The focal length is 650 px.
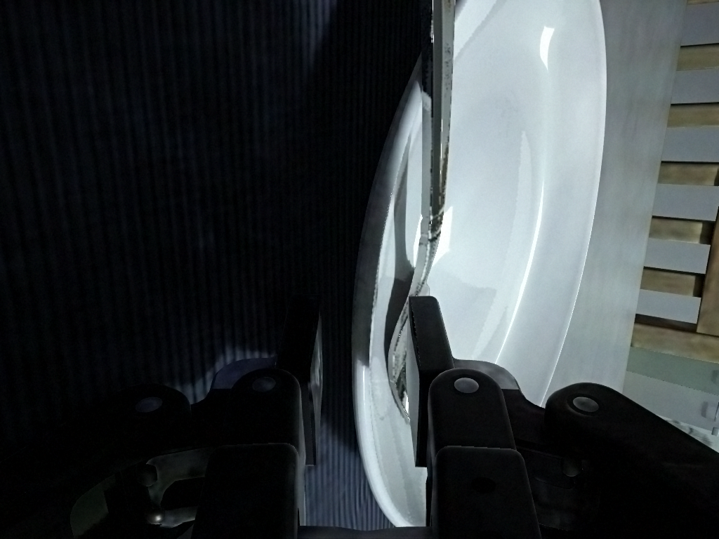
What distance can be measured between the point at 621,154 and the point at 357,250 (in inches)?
13.26

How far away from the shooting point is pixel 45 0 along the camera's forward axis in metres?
0.095

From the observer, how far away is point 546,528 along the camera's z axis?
0.110 m

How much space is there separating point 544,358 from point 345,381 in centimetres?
13.5

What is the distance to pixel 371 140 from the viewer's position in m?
0.176

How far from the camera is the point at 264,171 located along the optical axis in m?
0.142

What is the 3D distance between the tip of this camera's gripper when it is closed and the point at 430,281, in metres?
0.049

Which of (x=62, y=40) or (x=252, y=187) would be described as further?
(x=252, y=187)

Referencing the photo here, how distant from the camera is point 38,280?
10.3 cm

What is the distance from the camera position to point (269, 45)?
0.135 m

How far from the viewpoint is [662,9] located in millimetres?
470

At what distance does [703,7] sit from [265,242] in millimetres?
1386

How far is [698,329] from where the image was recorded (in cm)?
73.3

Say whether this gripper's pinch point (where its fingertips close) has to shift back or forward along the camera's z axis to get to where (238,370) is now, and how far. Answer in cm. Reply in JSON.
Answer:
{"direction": "back", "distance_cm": 3.1}

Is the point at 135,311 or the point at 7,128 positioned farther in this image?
the point at 135,311

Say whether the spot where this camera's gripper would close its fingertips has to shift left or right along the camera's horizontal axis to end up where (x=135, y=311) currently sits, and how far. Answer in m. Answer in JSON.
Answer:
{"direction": "left", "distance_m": 0.042}

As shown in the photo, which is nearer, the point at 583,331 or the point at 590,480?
the point at 590,480

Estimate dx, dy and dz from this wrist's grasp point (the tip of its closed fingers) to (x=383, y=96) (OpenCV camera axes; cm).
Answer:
(0.5, -6.2, 1.9)

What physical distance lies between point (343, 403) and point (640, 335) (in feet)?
2.133

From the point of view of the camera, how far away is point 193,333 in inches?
5.28

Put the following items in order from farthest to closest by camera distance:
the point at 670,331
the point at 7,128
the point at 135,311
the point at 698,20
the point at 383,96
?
1. the point at 698,20
2. the point at 670,331
3. the point at 383,96
4. the point at 135,311
5. the point at 7,128

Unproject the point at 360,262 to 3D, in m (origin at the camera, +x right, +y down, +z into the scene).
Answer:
(0.000, -0.002, 0.140)

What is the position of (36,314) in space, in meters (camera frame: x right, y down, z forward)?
(-0.052, 0.007, 0.104)

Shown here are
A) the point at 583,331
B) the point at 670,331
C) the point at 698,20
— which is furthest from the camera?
the point at 698,20

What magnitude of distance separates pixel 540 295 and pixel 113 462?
0.229 meters

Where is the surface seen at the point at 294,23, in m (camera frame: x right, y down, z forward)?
(-0.014, -0.053, 0.140)
